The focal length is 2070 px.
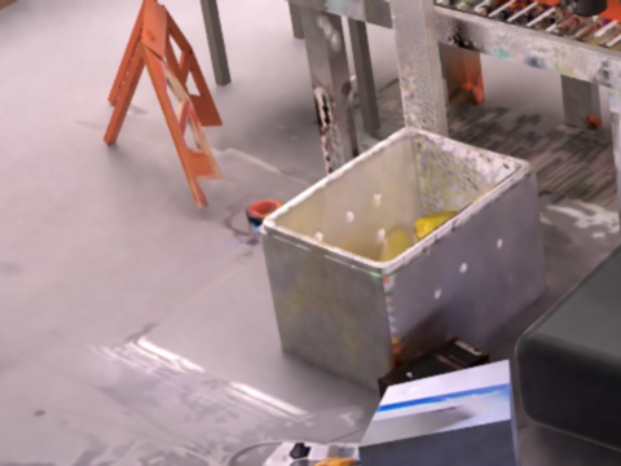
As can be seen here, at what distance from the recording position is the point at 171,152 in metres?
5.282

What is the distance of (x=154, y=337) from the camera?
4549 millimetres

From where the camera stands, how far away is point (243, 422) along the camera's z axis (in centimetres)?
422.5

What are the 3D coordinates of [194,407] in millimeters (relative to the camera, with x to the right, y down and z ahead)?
(-240, 361, 4298)

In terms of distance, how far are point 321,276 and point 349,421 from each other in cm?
29.8

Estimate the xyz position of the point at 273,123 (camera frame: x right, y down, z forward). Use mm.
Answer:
(-95, -281, 5334)

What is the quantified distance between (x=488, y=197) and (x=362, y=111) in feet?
3.343

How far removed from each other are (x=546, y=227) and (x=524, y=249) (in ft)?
1.135

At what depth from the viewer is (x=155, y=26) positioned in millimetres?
5042

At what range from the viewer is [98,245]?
4.929m

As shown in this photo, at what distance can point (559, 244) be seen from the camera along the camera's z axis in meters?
4.635

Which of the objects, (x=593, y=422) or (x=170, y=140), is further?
(x=170, y=140)

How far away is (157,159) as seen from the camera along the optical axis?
17.246 ft

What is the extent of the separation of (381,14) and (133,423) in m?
1.063

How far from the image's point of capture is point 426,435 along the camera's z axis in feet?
11.948

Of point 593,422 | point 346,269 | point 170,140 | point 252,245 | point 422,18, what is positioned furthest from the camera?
point 170,140
